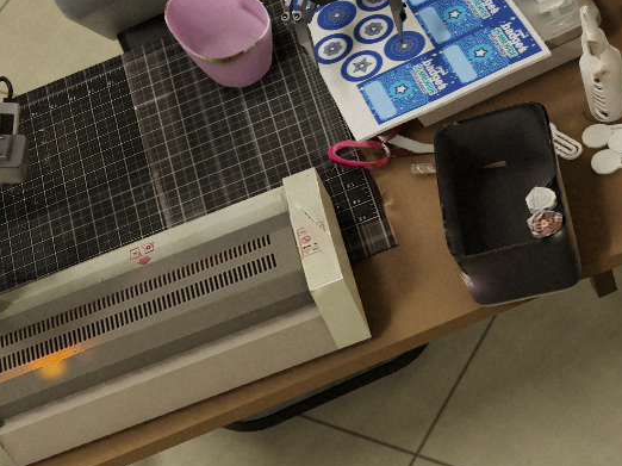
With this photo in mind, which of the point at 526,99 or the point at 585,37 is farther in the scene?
the point at 526,99

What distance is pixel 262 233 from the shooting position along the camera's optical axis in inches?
67.27

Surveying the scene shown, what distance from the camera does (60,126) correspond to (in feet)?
6.74

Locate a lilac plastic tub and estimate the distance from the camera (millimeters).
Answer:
(225, 23), 2047 millimeters

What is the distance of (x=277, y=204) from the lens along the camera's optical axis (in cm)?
177.8

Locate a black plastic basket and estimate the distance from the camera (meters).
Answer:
(498,225), 1.754 meters

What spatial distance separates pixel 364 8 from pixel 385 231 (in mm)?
279

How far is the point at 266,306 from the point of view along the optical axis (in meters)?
1.67

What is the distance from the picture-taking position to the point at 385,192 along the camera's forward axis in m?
1.83

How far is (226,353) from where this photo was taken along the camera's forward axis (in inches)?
66.21

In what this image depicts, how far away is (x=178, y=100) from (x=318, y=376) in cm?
45.3

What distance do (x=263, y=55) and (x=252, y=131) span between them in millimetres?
87

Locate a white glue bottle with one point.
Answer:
(613, 107)

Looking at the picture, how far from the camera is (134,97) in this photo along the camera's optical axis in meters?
2.04

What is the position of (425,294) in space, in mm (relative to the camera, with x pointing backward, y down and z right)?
(-1732, 62, 115)

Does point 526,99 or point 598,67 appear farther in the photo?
point 526,99

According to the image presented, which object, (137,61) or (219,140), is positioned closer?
(219,140)

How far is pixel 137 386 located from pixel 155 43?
55.2cm

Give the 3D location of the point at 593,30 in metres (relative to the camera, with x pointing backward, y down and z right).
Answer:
(-1.713, -0.199, 0.278)

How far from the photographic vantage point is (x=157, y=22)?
7.965ft
